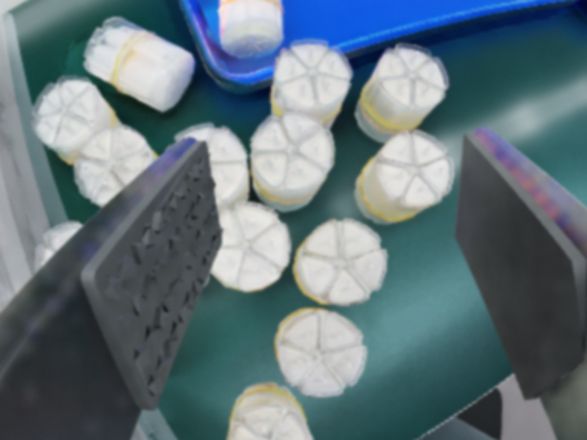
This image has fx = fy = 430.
measured depth of point [130, 365]	2in
depth to point [267, 82]	10in
est. distance point [358, 288] to point [130, 365]	6in
